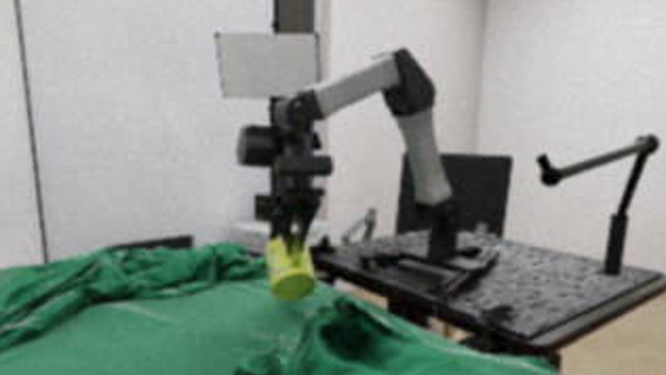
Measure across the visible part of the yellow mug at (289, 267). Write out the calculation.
True size: about 8.4 cm
Opposite edges: (267, 273), (311, 262)
Apparent size = sqrt((311 - 267)^2 + (273 - 262)^2) = 45 px
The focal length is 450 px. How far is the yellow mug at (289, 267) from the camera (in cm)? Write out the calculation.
Distance = focal length * true size / apparent size = 450 * 8.4 / 45 = 84.0 cm
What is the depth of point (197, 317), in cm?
84.5
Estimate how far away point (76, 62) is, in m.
1.777
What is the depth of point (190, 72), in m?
2.147
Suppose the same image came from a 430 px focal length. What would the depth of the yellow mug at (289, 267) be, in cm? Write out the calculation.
Distance = focal length * true size / apparent size = 430 * 8.4 / 45 = 80.3 cm
